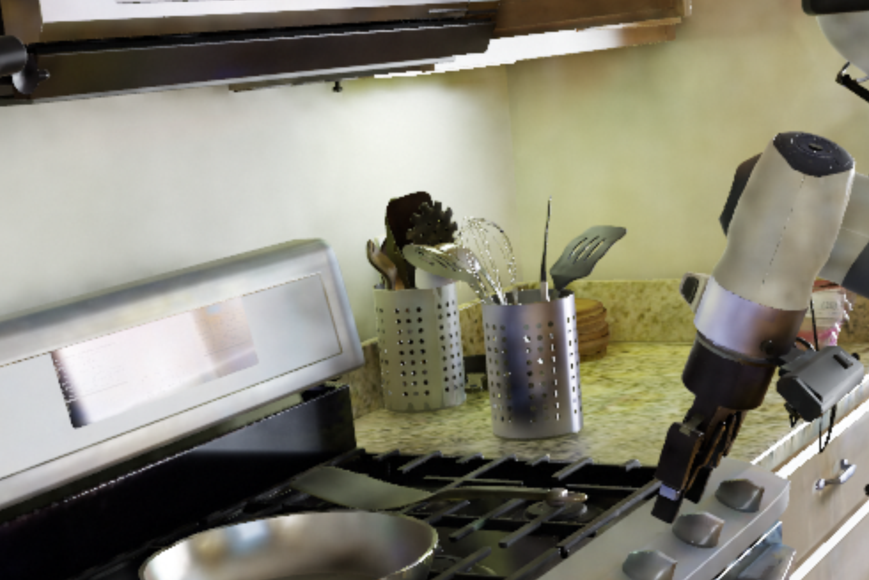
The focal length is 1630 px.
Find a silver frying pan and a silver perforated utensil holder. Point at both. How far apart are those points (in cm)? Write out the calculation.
Silver frying pan: at (336, 579), depth ≈ 152.1 cm
Silver perforated utensil holder: at (515, 334), depth ≈ 205.5 cm
Offset in the image plane ≈ 35.3 cm
Depth offset = 205.5 - 152.1 = 53.4 cm
Distance = √(offset in the image plane² + depth offset²) = √(35.3² + 53.4²) = 64.0 cm
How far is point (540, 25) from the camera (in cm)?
181.7
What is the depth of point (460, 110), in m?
2.59
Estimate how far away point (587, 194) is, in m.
2.68
